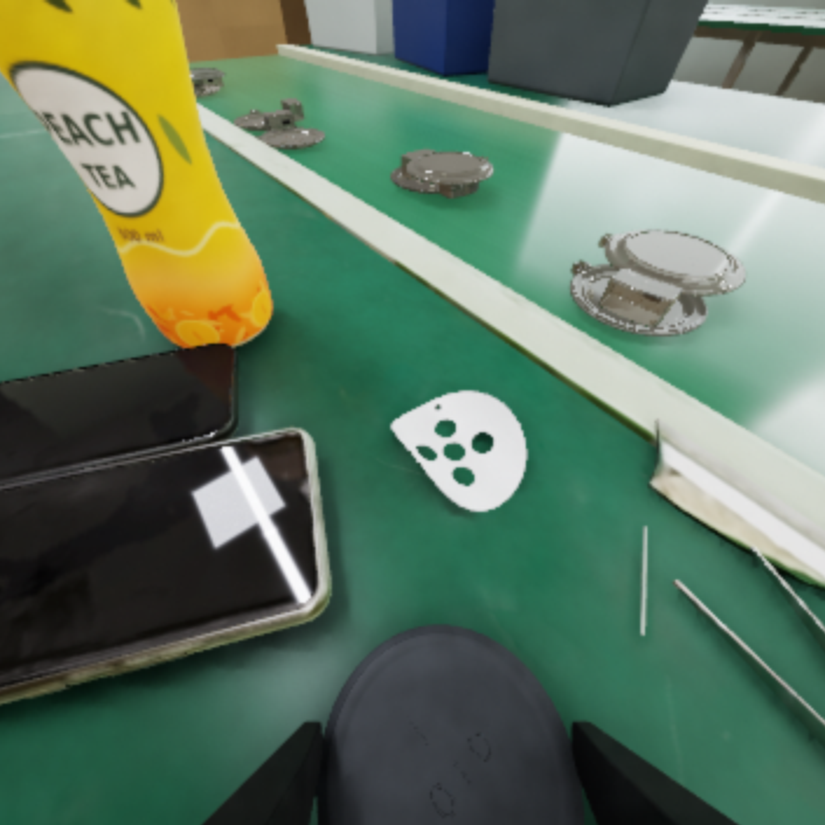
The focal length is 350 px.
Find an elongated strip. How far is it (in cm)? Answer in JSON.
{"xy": [681, 487], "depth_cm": 14.6}
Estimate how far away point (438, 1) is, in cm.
66.7
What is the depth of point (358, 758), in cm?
8.6
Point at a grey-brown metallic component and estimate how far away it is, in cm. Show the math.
Position in the image: (660, 272)
Opposite edges: (612, 278), (745, 278)
Size in pixels = 745 - 612 = 133 px
Real size ≈ 8.8 cm
Distance from the camera = focal length × real size / size in pixels = 350 × 8.8 / 133 = 23.2 cm
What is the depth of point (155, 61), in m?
0.120
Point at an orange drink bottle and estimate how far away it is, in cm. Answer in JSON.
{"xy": [80, 54], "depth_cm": 10.9}
